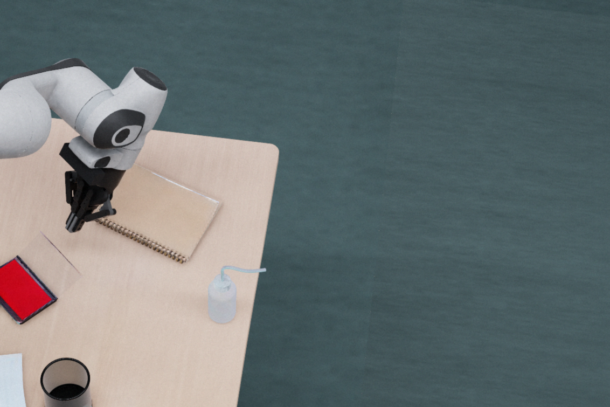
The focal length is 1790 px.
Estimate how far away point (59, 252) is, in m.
3.310
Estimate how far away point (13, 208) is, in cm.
342.3
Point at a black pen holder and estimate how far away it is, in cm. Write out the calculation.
Pixel: (74, 394)
Edges: (43, 394), (90, 390)
Size in pixels = sqrt((90 - 43)^2 + (394 - 390)^2) = 47 px
Real size ≈ 8.1 cm
Distance from the camera = focal length * real size / size in pixels = 1790 * 8.1 / 47 = 308.5 cm
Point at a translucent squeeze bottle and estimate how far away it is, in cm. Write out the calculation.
Pixel: (227, 306)
Edges: (208, 301), (235, 301)
Size in pixels = 235 - 208 = 27 px
Real size ≈ 5.1 cm
Distance from the camera = focal length * real size / size in pixels = 1790 * 5.1 / 27 = 338.1 cm
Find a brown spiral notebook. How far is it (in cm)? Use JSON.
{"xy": [165, 205], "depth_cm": 343.7}
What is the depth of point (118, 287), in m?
3.342
